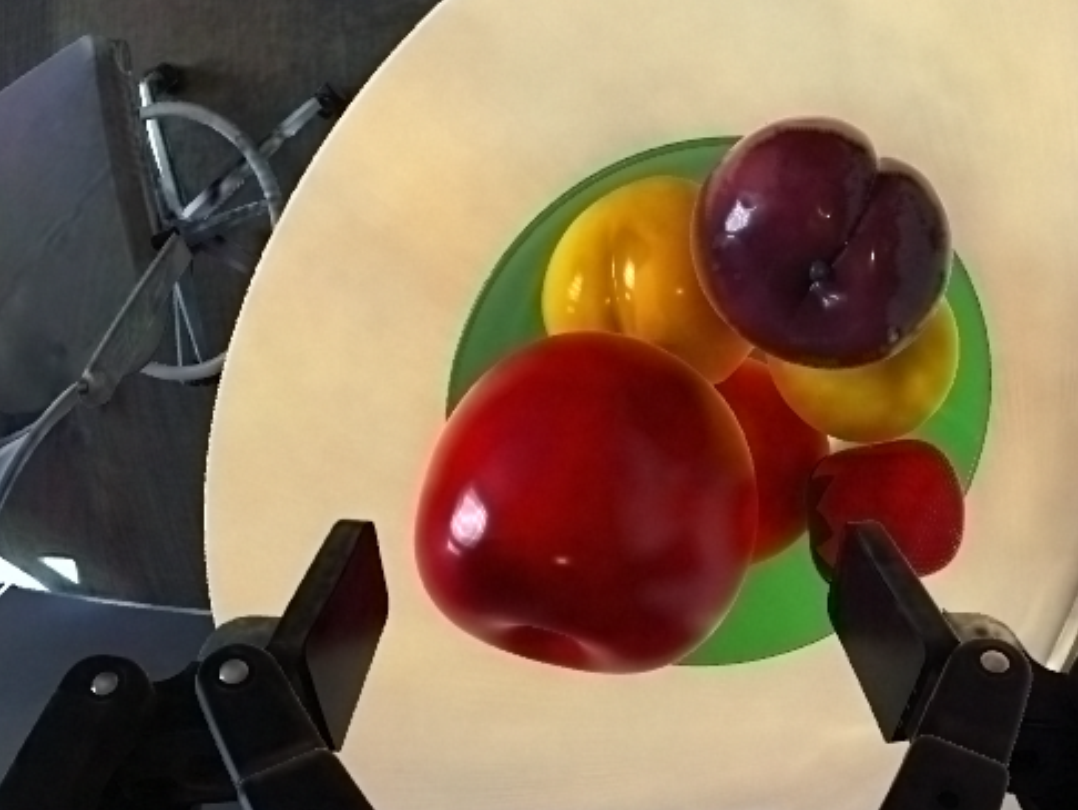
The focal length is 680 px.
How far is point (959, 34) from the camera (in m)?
0.205
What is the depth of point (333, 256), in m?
0.238
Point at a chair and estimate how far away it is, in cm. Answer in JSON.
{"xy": [12, 183], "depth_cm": 62.1}
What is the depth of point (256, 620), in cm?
9.1
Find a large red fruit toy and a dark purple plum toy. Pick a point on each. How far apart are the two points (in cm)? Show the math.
Large red fruit toy: at (615, 453), depth: about 12.4 cm
Dark purple plum toy: at (801, 236), depth: about 11.2 cm
Difference across the image: about 5.0 cm
Depth difference = 12.4 - 11.2 = 1.2 cm
Straight-line distance = sqrt(difference across the image^2 + depth difference^2) = sqrt(5.0^2 + 1.2^2) = 5.1 cm
